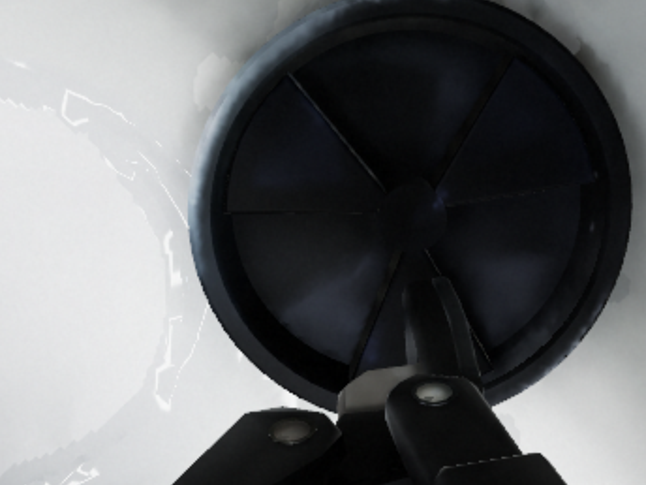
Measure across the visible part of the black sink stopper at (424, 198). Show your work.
Real size ~ 8.8 cm
Edge pixels: (187, 207), (630, 191)
Apparent size = sqrt((630 - 187)**2 + (207 - 191)**2) = 443 px
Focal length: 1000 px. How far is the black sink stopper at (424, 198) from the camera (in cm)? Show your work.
Distance = focal length * real size / apparent size = 1000 * 8.8 / 443 = 19.9 cm
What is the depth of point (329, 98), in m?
0.204
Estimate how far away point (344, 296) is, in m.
0.214
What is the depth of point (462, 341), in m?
0.142
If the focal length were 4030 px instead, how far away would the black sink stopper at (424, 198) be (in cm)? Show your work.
Distance = focal length * real size / apparent size = 4030 * 8.8 / 443 = 80.1 cm
